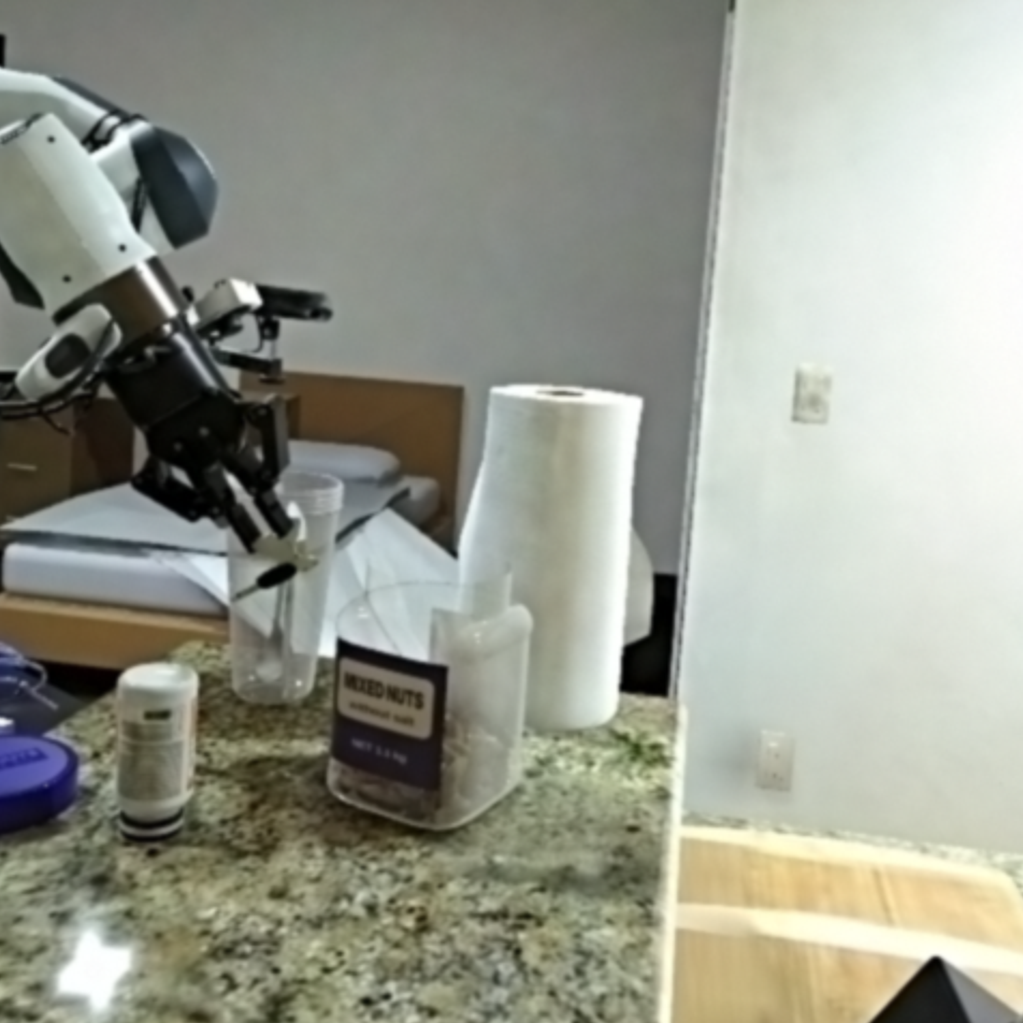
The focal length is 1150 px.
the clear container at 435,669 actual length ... 21 centimetres
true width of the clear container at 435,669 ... 14 centimetres
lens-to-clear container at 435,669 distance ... 77 centimetres
